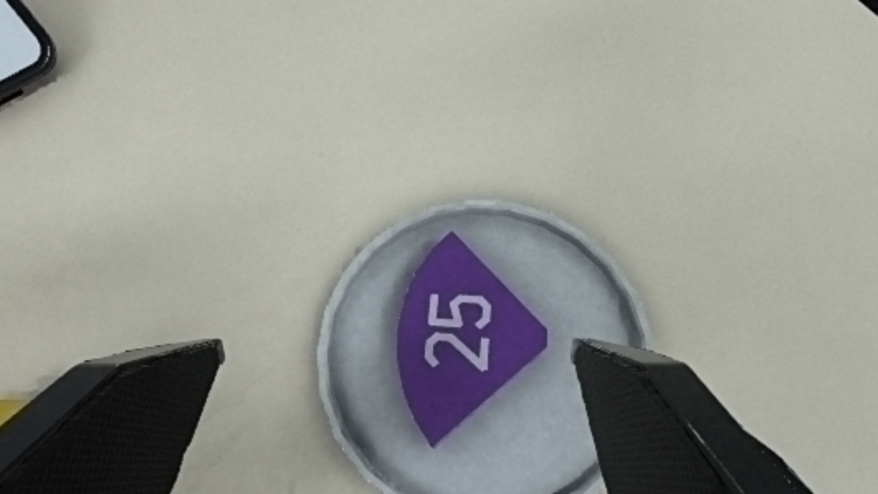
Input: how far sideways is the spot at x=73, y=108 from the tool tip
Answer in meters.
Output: Roughly 0.17 m to the left for the spot at x=73, y=108.
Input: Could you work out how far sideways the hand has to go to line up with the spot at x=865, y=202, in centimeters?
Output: 18 cm to the right or so.
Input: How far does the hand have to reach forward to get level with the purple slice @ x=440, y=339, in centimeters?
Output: Approx. 5 cm.
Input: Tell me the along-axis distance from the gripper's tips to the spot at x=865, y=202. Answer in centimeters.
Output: Still 10 cm.
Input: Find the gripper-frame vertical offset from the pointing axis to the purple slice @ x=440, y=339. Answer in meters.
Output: The up/down offset of the purple slice @ x=440, y=339 from the tool axis, in gripper coordinates, is 0.03 m down.
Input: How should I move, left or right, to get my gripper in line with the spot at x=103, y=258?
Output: Left, no doubt.
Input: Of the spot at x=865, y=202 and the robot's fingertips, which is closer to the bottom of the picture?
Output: The robot's fingertips are closer to the bottom edge than the spot at x=865, y=202.
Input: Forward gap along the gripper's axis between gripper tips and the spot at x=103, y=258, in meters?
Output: Still 0.10 m.
